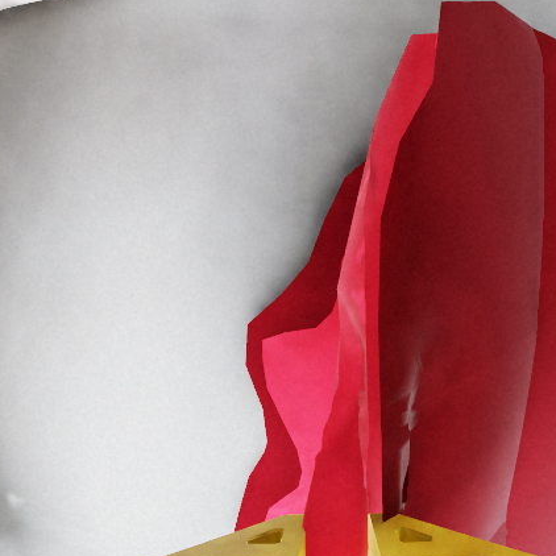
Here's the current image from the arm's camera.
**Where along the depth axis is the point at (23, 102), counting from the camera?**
about 12.8 centimetres

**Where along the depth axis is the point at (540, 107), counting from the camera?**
about 10.1 centimetres

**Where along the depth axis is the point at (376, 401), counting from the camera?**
about 10.6 centimetres

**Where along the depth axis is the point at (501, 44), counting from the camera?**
about 8.8 centimetres

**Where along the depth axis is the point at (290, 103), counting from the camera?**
about 13.9 centimetres

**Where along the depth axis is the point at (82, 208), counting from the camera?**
about 13.8 centimetres

